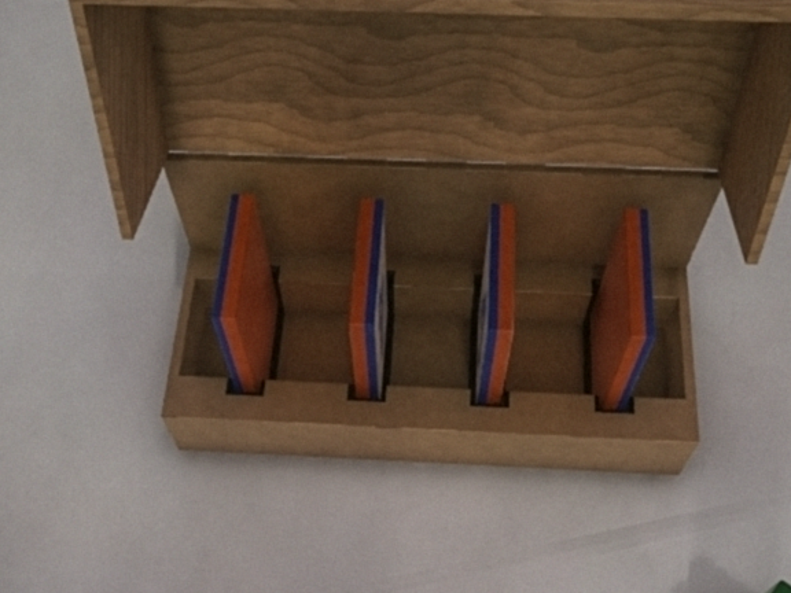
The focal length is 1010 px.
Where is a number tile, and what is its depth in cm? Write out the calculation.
Position in the image: (611, 350)
Endpoints: (622, 214), (622, 410)
Apparent size = 410 - 214 = 196 px
Real size: about 6.8 cm
Distance from the camera = focal length * real size / apparent size = 1010 * 6.8 / 196 = 35.0 cm
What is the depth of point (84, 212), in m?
0.439
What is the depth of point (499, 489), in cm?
37.9
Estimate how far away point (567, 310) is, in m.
0.390
